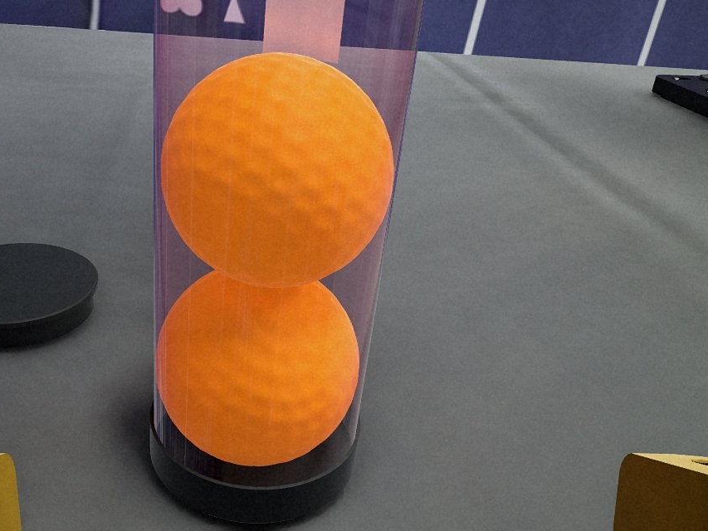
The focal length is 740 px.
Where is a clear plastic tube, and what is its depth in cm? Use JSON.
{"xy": [268, 79], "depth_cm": 9.6}
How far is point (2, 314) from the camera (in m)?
0.173
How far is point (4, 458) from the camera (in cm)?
9.1
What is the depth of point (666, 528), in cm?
8.4
